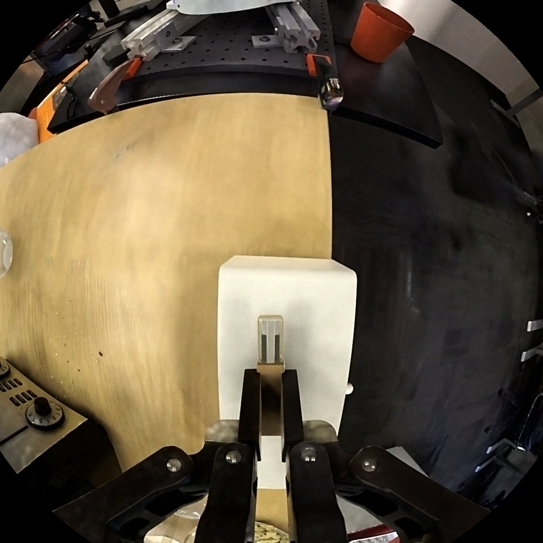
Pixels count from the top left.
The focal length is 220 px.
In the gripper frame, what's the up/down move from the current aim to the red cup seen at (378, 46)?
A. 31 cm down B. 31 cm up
B. 31 cm up
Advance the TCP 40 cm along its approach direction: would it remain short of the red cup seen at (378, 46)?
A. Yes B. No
B. No
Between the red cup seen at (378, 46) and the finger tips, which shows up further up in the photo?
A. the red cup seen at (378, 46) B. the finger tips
A. the red cup seen at (378, 46)
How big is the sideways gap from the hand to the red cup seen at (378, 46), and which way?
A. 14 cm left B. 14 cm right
B. 14 cm right
